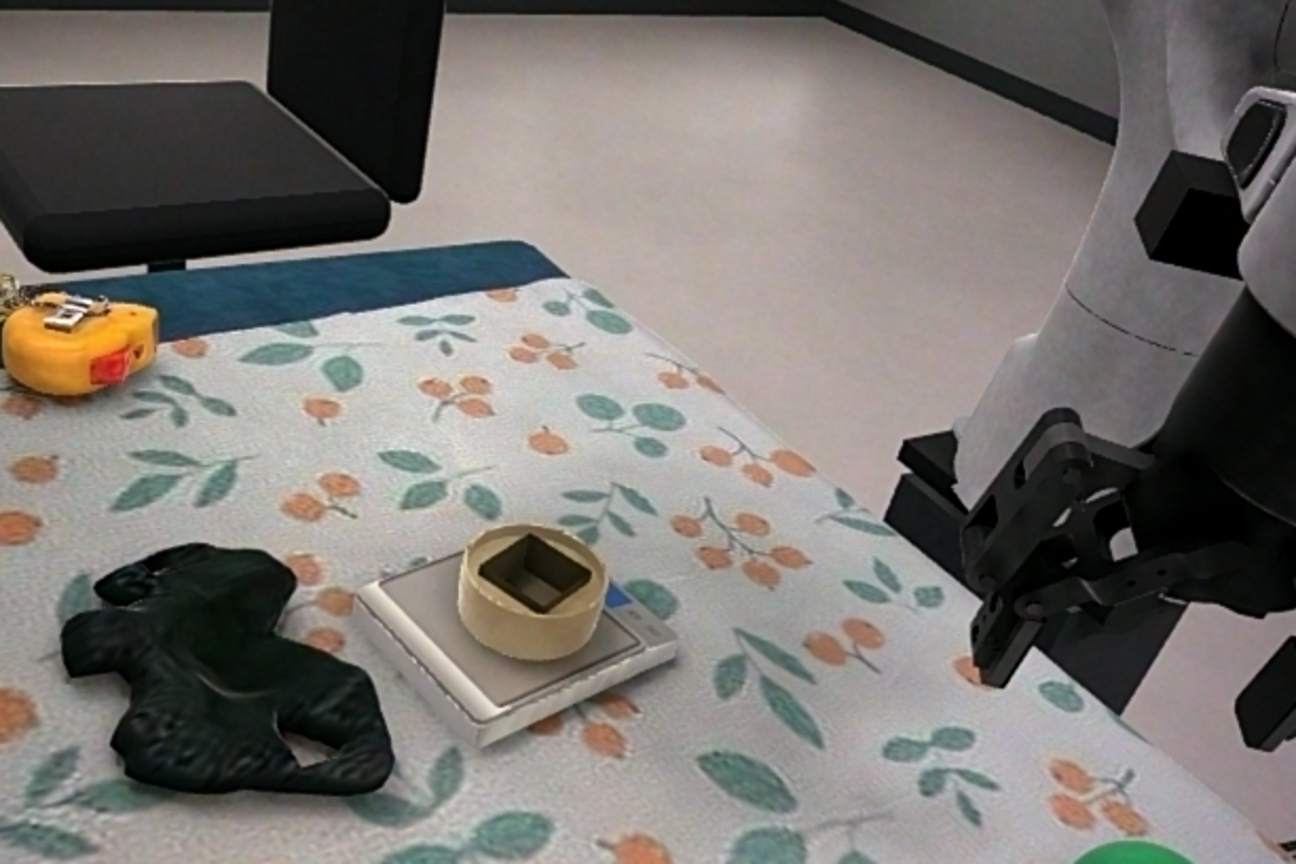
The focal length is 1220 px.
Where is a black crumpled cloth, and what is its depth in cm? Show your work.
Location: (206, 702)
Edges: (118, 752), (309, 644)
Size in the image = √((309 - 118)² + (752 - 644)²) = 219 px
Physical size ≈ 8.8 cm
Distance from the camera = focal length × physical size / size in the image = 1220 × 8.8 / 219 = 49.0 cm
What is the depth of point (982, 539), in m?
0.39
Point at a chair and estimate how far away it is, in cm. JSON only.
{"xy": [341, 117], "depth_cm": 166.5}
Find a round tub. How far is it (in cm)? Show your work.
Location: (559, 588)
Edges: (461, 574), (602, 609)
Size in the image = √((602 - 461)² + (609 - 574)²) = 145 px
Physical size ≈ 6.6 cm
Distance from the camera = focal length × physical size / size in the image = 1220 × 6.6 / 145 = 55.5 cm
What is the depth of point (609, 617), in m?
0.59
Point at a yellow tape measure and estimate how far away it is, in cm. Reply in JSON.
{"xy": [36, 339], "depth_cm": 66.4}
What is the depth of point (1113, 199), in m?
0.66
